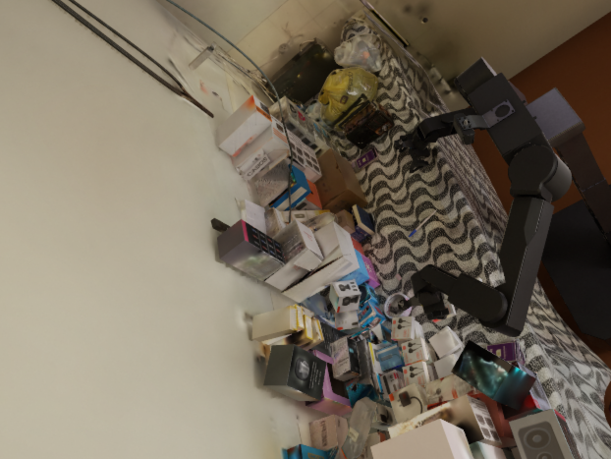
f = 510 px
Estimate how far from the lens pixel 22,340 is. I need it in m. 1.02
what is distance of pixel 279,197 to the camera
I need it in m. 2.02
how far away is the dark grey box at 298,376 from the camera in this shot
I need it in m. 1.49
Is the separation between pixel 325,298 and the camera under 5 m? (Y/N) Y.
